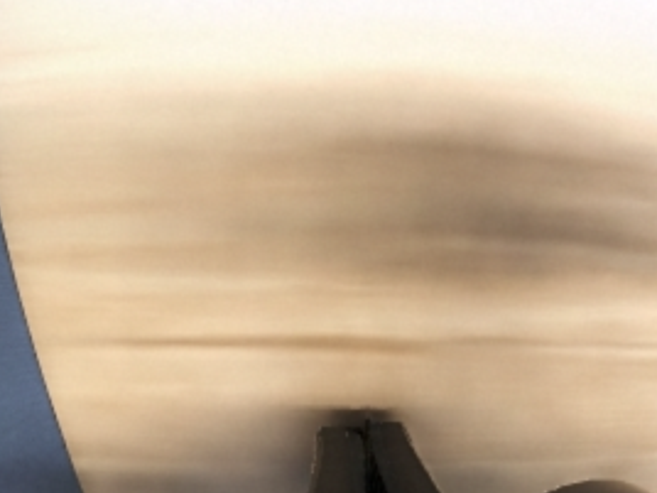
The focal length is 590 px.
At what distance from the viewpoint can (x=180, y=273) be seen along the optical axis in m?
0.09

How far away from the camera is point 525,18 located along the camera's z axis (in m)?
0.07

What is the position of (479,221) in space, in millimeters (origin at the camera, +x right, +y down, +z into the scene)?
(23, -4, 87)

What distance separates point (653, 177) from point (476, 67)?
34mm

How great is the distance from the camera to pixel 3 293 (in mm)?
89

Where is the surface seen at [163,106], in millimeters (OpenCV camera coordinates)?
(-22, -20, 78)

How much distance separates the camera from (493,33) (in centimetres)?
7.5

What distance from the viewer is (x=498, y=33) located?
7.5cm

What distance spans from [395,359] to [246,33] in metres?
0.06

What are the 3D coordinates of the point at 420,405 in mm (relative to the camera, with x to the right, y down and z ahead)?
(17, 28, 103)

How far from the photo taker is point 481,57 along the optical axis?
0.252 ft

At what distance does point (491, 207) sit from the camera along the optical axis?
86 mm

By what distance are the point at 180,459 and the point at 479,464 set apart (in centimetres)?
6.0

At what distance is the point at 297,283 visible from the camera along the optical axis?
3.58 inches

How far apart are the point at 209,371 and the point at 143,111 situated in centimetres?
4.5

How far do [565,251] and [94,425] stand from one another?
90 millimetres

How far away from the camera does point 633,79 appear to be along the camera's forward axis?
0.255 ft
